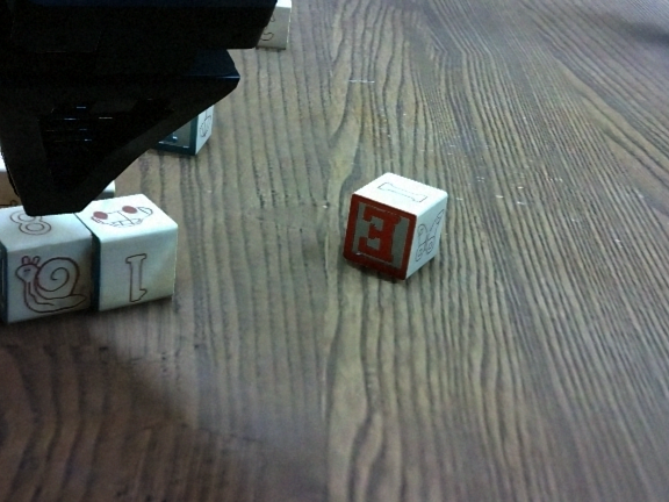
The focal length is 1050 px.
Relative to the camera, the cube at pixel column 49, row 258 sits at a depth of 35.1 centimeters.
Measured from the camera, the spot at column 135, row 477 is 29.5 centimeters away.
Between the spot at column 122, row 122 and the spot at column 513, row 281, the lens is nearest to the spot at column 122, row 122.
